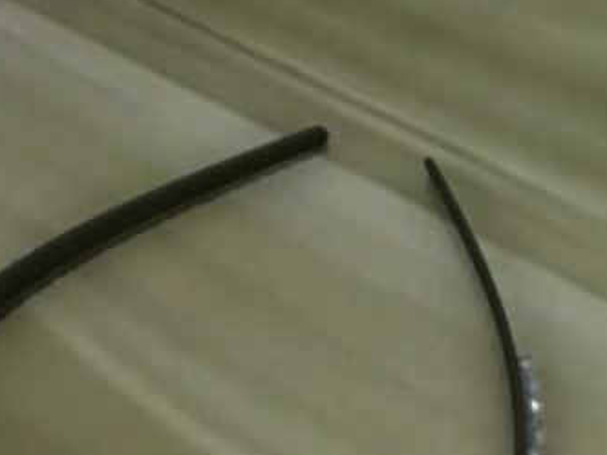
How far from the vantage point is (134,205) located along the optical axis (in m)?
0.292

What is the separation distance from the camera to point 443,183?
28.2 cm

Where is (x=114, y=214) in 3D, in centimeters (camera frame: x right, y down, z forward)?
(-3.8, -0.3, 29.1)

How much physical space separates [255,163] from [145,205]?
0.95 inches

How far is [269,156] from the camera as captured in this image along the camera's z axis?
296mm

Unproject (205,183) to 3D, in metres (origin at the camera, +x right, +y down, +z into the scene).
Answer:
(-0.020, -0.009, 0.295)

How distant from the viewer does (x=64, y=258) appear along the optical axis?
0.292 m

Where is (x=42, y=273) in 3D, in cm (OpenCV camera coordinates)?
(-5.2, 0.9, 29.1)

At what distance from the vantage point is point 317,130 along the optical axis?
11.67 inches

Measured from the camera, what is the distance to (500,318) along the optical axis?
0.853 ft

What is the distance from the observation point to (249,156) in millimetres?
295

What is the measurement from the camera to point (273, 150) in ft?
0.970

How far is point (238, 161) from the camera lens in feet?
0.966
